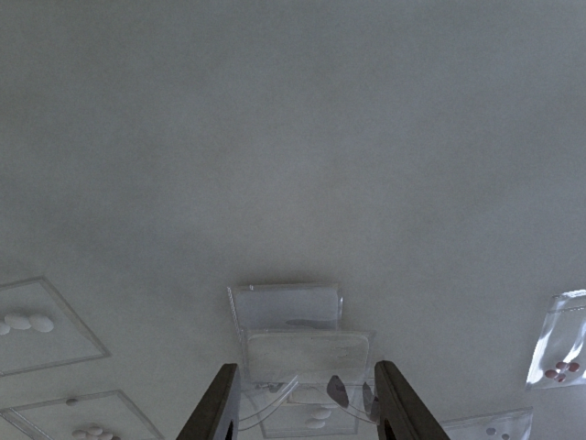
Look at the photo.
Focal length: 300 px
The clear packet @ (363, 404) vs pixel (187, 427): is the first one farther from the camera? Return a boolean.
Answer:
true
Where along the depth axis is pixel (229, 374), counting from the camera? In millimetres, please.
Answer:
approx. 89 mm
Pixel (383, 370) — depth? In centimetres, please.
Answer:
approx. 9.0 cm
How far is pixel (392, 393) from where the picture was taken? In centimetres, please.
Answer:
approx. 8.0 cm
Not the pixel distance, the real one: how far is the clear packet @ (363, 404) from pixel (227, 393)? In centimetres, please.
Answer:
approx. 4.3 cm
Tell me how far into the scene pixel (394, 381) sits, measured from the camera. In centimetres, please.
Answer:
approx. 8.5 cm
